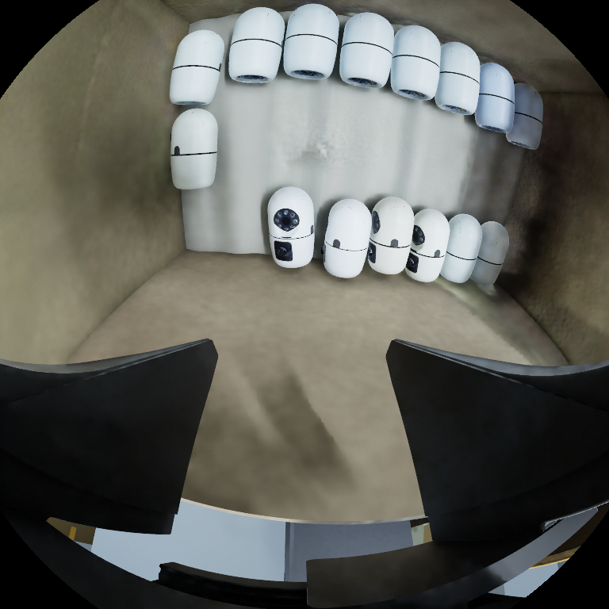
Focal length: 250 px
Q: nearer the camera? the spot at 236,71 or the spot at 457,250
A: The spot at 236,71
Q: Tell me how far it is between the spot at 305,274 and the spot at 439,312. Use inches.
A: 8.6 inches
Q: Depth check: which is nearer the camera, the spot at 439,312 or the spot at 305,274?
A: The spot at 439,312
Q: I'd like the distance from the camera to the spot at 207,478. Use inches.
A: 4.7 inches
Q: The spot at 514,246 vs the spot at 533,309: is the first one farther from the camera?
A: Yes
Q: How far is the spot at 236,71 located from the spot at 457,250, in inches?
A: 16.5 inches
